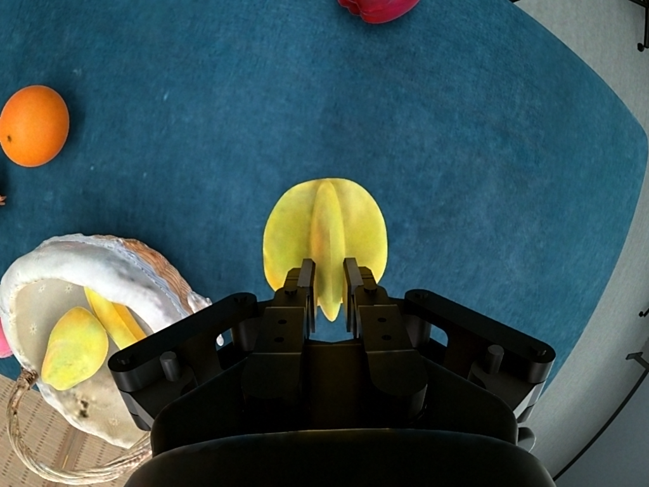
what depth is the orange at (34, 107) at
a: 16.5 centimetres b: 2.3 centimetres c: 4.4 centimetres d: 8.5 centimetres
Answer:
a
Does the camera see the yellow fruit at (72, 339) from a shorter distance than the point at (204, 378)?
a: Yes b: No
Answer:
b
What's the range from the camera to the point at (283, 339)?
a: 4.4 centimetres b: 7.8 centimetres
Answer:
b
How far away does the point at (36, 137) sit from the point where this was shot?
a: 4.3 centimetres b: 17.5 centimetres c: 8.7 centimetres
Answer:
b
Estimate how far from the lens the point at (38, 256) is.
a: 25.4 centimetres b: 15.8 centimetres
Answer:
b
